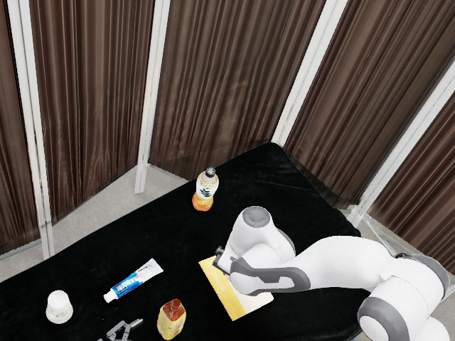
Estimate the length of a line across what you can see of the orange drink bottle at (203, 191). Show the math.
Physical span ~ 5.8 cm
Endpoints: (196, 189), (213, 194)
Span in pixels = sqrt((213 - 196)**2 + (194 - 189)**2) = 18 px
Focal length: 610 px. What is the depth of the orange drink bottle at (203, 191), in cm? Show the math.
Distance = focal length * physical span / span in pixels = 610 * 5.8 / 18 = 196.6 cm
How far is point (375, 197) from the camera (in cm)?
255.1
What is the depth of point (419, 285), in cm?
118.9
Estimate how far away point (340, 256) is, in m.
1.256
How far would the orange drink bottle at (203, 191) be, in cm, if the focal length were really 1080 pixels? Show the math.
Distance = focal length * physical span / span in pixels = 1080 * 5.8 / 18 = 348.0 cm
